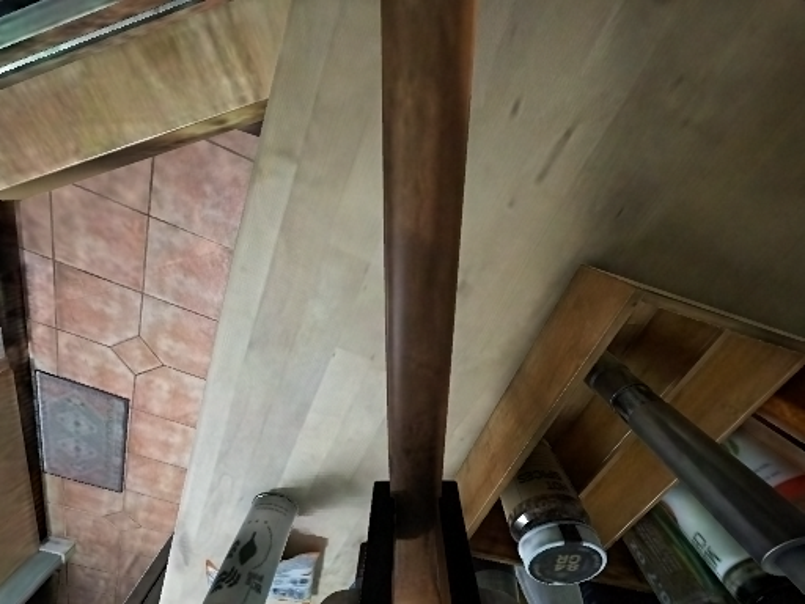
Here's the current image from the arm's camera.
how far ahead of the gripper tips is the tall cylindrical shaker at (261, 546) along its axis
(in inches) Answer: 3.3 inches.
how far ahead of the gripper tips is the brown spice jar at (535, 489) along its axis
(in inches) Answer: 2.7 inches.
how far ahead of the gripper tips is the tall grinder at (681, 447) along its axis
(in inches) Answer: 1.2 inches.
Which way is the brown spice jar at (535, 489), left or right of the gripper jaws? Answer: Right.
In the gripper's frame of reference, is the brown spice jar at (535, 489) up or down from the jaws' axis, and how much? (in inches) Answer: 4.1 inches down.
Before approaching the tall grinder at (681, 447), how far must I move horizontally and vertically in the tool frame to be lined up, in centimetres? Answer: 12.8 centimetres to the right, 1.4 centimetres down.
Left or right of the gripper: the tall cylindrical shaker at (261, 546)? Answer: Left.
